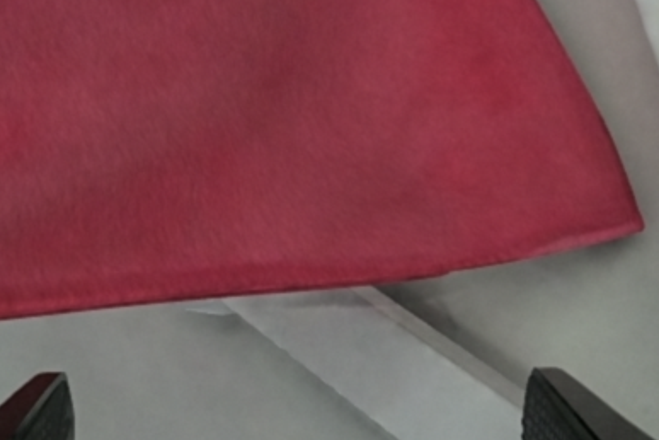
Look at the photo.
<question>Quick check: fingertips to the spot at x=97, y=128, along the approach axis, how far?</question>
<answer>98 mm</answer>
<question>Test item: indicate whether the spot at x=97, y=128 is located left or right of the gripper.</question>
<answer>left</answer>
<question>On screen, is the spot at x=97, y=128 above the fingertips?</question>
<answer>yes</answer>
